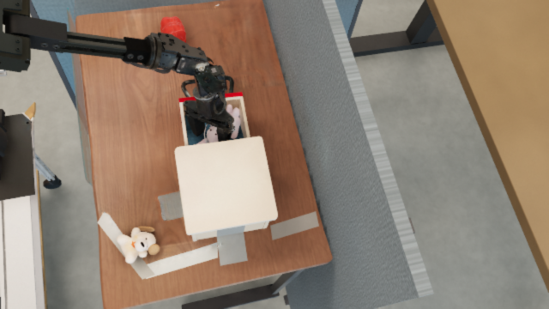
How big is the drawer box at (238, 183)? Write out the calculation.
Real size ≈ 15.2 cm
Edges: (180, 195), (270, 178)
Size in the image = √((270 − 180)² + (195 − 178)²) = 92 px
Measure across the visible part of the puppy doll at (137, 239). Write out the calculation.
Real size ≈ 5.3 cm
Edges: (133, 228), (143, 257)
Size in the image = √((143 − 133)² + (257 − 228)²) = 31 px
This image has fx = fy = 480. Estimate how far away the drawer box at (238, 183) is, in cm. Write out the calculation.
Distance from the camera = focal length × real size / size in the image = 480 × 15.2 / 92 = 79.3 cm
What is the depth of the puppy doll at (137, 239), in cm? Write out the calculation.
Distance from the camera = focal length × real size / size in the image = 480 × 5.3 / 31 = 82.1 cm
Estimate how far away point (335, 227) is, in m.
0.84
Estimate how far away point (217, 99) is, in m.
0.81
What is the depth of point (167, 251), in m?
0.84
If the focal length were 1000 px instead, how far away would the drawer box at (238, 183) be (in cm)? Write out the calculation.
Distance from the camera = focal length × real size / size in the image = 1000 × 15.2 / 92 = 165.2 cm
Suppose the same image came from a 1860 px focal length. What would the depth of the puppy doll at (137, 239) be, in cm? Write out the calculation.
Distance from the camera = focal length × real size / size in the image = 1860 × 5.3 / 31 = 318.0 cm
